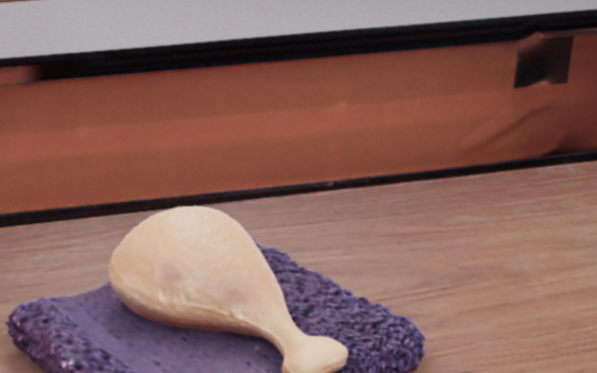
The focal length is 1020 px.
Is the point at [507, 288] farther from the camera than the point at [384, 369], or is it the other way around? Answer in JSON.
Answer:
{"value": "point at [507, 288]"}
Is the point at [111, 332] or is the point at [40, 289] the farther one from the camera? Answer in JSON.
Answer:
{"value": "point at [40, 289]"}
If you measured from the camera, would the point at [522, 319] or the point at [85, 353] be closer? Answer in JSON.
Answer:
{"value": "point at [85, 353]"}
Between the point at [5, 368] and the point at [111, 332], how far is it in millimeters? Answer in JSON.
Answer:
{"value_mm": 42}
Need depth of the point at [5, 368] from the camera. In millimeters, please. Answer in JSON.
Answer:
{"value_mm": 349}
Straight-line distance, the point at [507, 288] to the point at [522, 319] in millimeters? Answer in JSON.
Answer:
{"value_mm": 23}
